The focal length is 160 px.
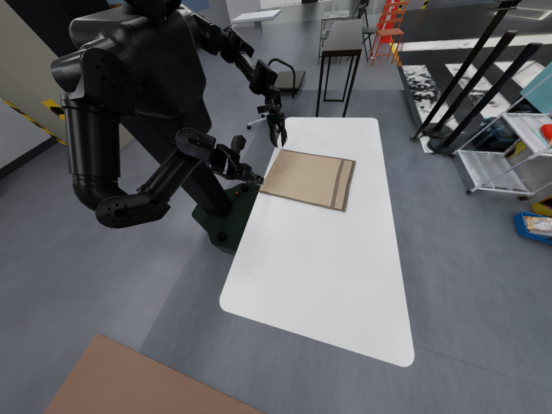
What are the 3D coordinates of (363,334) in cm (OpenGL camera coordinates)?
(25.5, -37.1, -46.7)

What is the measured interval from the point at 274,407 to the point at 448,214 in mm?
1979

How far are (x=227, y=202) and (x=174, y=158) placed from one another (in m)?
0.82

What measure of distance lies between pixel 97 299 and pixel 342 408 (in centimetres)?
196.4

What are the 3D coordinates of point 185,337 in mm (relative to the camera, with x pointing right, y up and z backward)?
(-648, -938, -1150)

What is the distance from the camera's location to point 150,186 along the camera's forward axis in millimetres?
445

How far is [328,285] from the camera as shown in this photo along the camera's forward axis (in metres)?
0.55

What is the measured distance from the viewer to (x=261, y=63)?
72.5 cm

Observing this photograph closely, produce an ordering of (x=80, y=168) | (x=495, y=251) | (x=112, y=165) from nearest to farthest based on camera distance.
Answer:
(x=80, y=168) → (x=112, y=165) → (x=495, y=251)

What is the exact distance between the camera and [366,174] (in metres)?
0.78

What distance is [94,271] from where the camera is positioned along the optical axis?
1.50m

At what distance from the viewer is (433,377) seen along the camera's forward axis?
36.50 inches

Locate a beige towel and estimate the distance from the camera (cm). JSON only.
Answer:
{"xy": [286, 180], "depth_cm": 82.0}

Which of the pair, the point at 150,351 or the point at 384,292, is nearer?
the point at 384,292

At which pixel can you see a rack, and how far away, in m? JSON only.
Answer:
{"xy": [499, 175], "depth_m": 1.318}

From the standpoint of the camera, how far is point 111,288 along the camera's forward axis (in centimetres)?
139.7

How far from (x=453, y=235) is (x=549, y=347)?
724 mm

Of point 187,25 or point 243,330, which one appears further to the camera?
point 243,330

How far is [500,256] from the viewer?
4.021 feet
